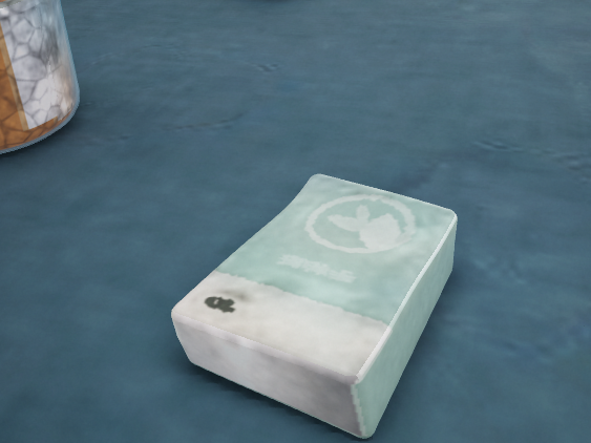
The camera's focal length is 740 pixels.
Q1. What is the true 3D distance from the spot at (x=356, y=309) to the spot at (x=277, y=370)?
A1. 0.024 m.

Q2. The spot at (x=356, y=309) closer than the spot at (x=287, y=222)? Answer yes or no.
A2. Yes.

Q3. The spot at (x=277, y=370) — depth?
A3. 0.170 m.

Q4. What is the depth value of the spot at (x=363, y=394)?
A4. 0.163 m.

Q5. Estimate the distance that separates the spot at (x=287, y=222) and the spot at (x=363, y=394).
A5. 0.060 m.

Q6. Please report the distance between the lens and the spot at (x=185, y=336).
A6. 0.181 m.

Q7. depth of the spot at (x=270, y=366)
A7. 0.171 m.

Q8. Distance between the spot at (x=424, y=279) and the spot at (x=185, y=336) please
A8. 0.062 m.

